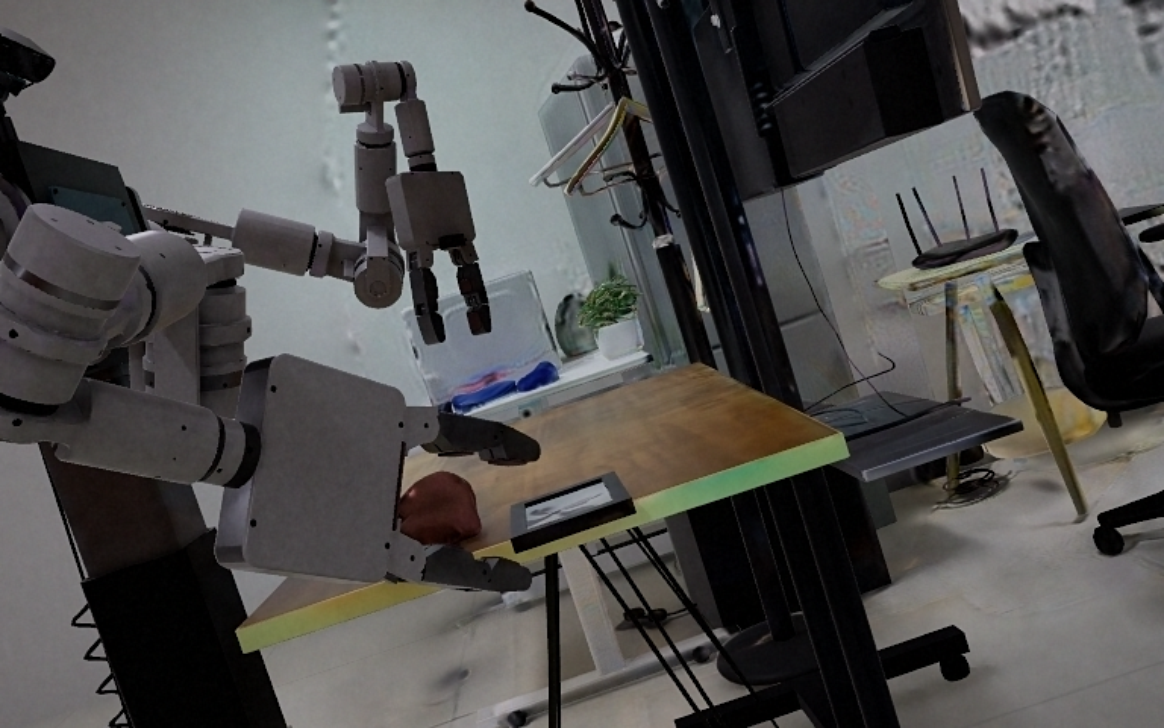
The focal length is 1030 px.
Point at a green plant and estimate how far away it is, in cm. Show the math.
Pixel: (616, 345)
Opposite edges: (592, 288), (642, 348)
Size in pixels = sqrt((642 - 592)^2 + (348 - 288)^2) = 78 px
True size ≈ 19.0 cm
Depth = focal length * true size / size in pixels = 1030 * 19.0 / 78 = 250.9 cm
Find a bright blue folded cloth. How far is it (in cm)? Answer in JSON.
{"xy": [467, 405], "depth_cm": 234.6}
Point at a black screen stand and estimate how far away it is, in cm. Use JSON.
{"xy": [726, 122], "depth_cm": 162.9}
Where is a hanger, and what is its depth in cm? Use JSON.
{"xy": [608, 134], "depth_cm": 221.1}
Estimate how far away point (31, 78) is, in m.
1.370
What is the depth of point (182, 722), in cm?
132.2
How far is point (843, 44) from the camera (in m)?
1.169
